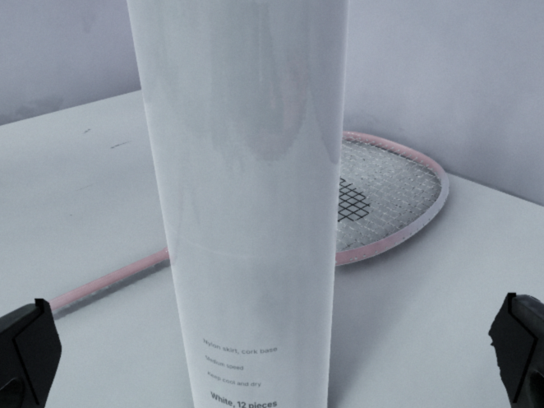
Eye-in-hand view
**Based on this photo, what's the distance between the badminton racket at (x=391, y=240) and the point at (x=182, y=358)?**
16.3 centimeters

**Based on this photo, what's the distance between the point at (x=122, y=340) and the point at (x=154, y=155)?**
16.8 centimeters

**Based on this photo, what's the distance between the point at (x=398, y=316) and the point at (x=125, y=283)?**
18.1 centimeters

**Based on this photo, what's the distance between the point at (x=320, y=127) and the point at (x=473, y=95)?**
34.0 centimeters

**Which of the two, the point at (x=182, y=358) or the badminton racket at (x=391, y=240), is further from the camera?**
the badminton racket at (x=391, y=240)

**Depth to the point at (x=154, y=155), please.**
15.1 centimeters

